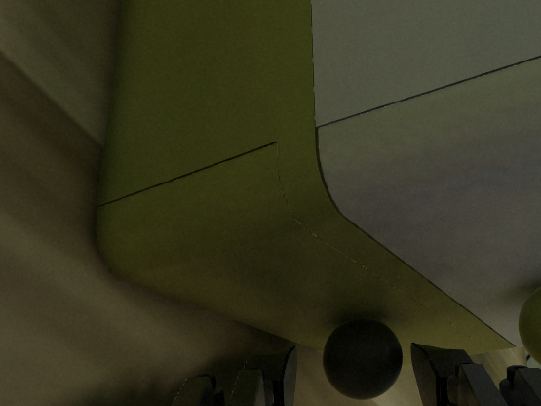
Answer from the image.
<question>distance camera point <506, 19>
a: 2.5 inches b: 5.1 inches c: 1.2 inches d: 10.5 inches</question>
<answer>b</answer>
<question>Of point <460, 316> and point <388, 168>, which sits deeper in the scene?
a: point <460, 316> b: point <388, 168></question>
<answer>a</answer>
<question>From where the camera sits, does point <182, 193> lie nearer than point <360, 189>?
a: Yes b: No</question>
<answer>b</answer>
